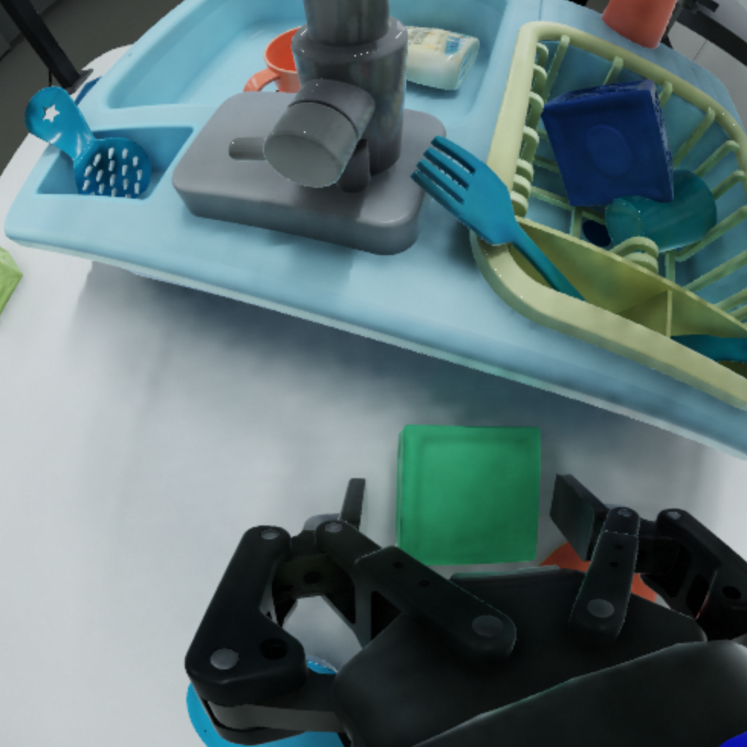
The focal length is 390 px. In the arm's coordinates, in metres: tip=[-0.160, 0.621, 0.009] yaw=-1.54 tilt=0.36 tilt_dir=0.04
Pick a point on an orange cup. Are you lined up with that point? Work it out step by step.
Orange cup: pixel (622, 14)
Where the gripper would land: (449, 482)
Gap right in the picture ≈ 0.104 m
Gap up in the picture ≈ 0.251 m
Picture right, in the arm's axes = (cos(yaw), sin(yaw)) = (cos(-1.54), sin(-1.54)) = (0.031, -1.000)
Picture up, in the arm's axes = (-sin(yaw), cos(yaw)) = (1.000, 0.031)
Move = gap right × picture right + gap up × picture up = 0.104 × (0.031, -1.000) + 0.251 × (1.000, 0.031) = (0.254, -0.096) m
New position = tip + move = (-0.160, 0.621) + (0.254, -0.096) = (0.094, 0.525) m
Distance to move = √(0.254² + (-0.096)²) = 0.272 m
Lined up (within 0.02 m)? 0.272 ≥ 0.02, so no
